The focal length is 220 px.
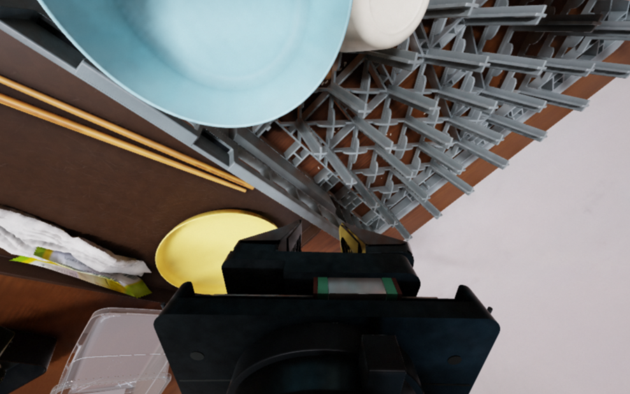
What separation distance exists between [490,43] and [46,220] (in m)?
0.578

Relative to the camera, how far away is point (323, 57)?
119mm

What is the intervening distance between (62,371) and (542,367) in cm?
81.0

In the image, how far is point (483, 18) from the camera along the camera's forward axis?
0.734 feet

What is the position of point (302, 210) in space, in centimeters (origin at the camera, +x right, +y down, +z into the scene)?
(-1.3, 1.3, 22.6)

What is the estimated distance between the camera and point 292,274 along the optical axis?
79mm

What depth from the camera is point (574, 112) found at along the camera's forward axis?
40.4 centimetres

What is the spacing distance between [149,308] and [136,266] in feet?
0.438

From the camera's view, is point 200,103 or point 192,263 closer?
point 200,103

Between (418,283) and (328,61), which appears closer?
(418,283)

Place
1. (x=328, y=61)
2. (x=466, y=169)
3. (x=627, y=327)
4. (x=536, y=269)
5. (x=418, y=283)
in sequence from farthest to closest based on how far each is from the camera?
(x=466, y=169)
(x=536, y=269)
(x=627, y=327)
(x=328, y=61)
(x=418, y=283)

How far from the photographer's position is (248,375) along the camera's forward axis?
0.203 feet

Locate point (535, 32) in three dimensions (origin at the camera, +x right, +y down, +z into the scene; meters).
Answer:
(0.274, -0.204, 0.271)

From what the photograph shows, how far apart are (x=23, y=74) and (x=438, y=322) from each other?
32.7 centimetres

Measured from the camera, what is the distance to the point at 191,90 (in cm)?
12.8

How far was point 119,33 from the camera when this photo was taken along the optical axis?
0.107 meters

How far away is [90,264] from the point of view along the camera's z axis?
11.29 inches
